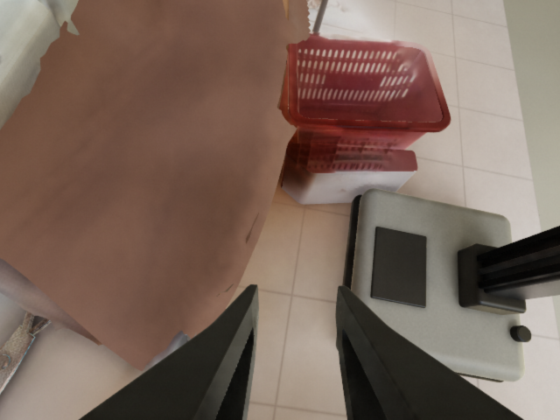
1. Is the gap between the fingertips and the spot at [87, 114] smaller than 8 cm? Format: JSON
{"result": false}
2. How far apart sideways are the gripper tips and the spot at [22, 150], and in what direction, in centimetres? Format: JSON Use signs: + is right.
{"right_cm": -14.0}
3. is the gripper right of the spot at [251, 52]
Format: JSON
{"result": true}
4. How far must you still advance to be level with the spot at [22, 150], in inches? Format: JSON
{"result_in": 2.8}
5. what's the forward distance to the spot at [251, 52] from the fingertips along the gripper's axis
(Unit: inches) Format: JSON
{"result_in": 7.4}
